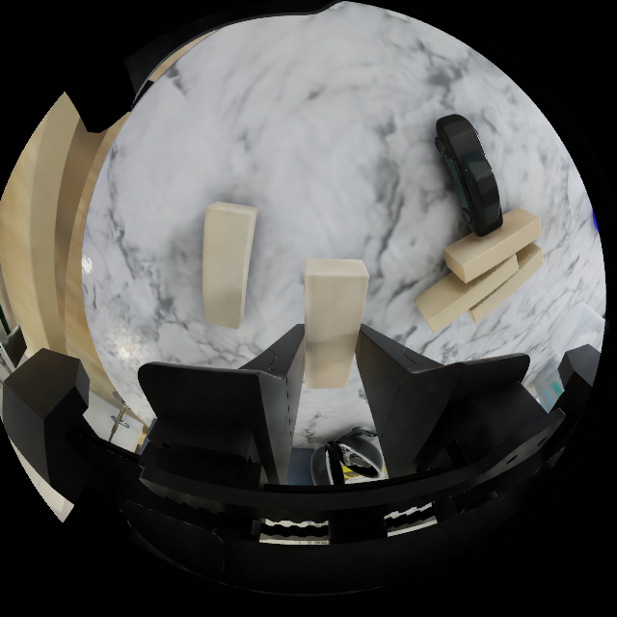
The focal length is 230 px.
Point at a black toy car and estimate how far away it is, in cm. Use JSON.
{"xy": [476, 209], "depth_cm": 9.1}
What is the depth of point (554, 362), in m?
0.197
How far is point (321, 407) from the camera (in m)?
0.222
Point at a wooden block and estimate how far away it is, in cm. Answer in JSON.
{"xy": [333, 350], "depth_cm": 10.7}
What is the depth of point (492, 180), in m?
0.076
